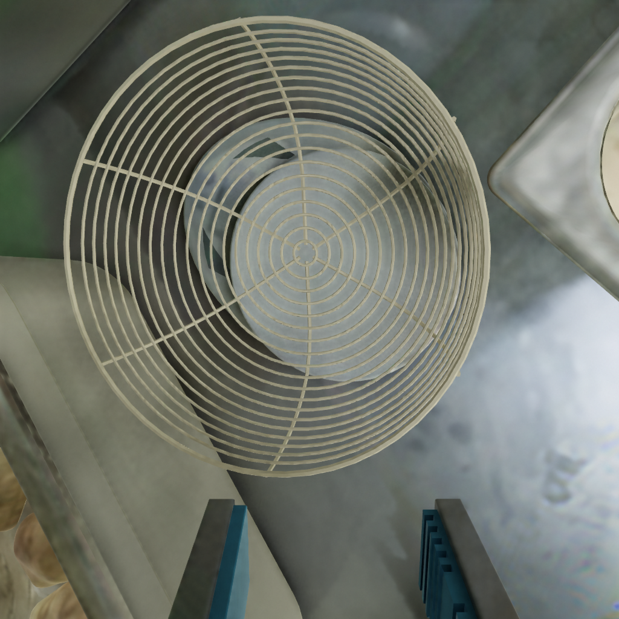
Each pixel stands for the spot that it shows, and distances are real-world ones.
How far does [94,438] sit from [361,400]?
0.133m

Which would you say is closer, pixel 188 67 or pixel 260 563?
pixel 188 67

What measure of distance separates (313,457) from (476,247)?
0.165 meters

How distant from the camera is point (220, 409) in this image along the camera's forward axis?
248 millimetres

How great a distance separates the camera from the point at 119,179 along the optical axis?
327 millimetres

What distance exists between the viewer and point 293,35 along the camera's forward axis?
28.6 cm

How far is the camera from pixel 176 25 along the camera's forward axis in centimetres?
30.5

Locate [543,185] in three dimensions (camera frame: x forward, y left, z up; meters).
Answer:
(0.171, -0.071, 0.038)

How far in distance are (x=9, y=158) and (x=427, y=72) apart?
25.7 cm

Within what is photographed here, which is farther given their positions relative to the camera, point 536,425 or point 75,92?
point 75,92

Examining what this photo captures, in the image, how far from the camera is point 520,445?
27.7 centimetres

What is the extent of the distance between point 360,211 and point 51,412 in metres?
0.154

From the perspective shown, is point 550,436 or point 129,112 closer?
point 550,436

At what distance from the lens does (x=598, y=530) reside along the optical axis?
271mm

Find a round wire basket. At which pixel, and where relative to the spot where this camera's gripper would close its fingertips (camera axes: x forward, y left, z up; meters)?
(480,294), offset (0.048, -0.049, 0.059)

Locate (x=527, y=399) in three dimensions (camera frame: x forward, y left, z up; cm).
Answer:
(27.3, -10.6, -4.4)

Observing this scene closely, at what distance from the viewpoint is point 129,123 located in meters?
0.226

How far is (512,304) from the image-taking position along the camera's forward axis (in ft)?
0.885
